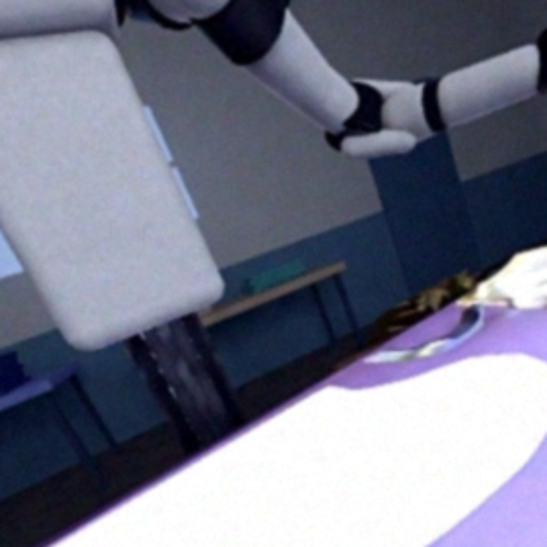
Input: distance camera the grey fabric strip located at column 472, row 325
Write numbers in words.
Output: Four hundred forty-three millimetres.
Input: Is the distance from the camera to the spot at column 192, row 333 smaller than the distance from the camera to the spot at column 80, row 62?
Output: Nope.
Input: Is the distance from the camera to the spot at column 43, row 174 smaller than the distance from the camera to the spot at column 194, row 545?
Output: Nope.
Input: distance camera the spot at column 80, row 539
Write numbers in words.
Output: Three hundred fifty-two millimetres.
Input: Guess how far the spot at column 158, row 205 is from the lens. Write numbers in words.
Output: Four hundred seventy-one millimetres.
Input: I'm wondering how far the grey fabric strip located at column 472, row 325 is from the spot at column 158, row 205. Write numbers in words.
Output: Three hundred eighty-eight millimetres.
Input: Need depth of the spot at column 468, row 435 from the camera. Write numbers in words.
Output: Two hundred forty millimetres.
